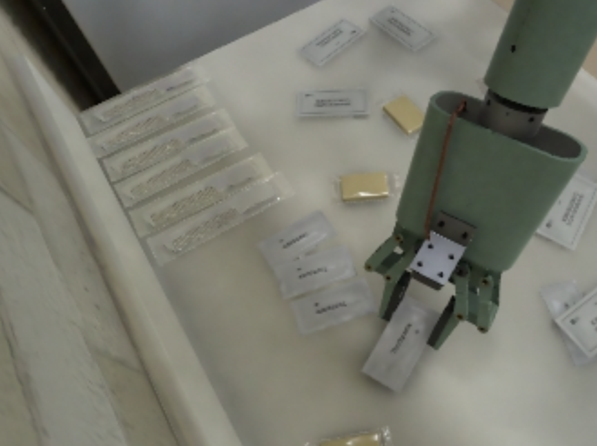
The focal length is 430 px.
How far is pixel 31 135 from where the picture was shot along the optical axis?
1.421 feet

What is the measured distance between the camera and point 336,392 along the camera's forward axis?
1.292 ft

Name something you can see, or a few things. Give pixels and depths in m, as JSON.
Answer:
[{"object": "white toothpaste packet", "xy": [354, 303], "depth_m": 0.434}, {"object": "white comb packet", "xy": [196, 102], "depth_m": 0.605}]

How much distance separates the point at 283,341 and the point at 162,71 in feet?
2.098

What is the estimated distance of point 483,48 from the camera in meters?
0.602

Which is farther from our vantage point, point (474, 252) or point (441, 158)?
point (474, 252)

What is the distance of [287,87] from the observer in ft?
1.990

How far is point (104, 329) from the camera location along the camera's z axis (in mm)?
299

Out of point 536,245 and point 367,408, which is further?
point 536,245

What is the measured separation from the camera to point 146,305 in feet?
1.195

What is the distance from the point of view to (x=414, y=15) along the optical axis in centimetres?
65.1

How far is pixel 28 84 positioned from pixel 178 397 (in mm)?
392

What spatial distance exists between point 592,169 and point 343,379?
373 mm

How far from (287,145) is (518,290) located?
31.6 cm

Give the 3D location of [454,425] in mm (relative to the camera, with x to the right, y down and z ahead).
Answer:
(142, 183, 364)

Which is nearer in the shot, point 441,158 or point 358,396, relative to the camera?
point 441,158

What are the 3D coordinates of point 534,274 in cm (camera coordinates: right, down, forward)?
(24.5, 5.4, 42.8)

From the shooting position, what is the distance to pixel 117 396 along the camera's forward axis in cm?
25.1
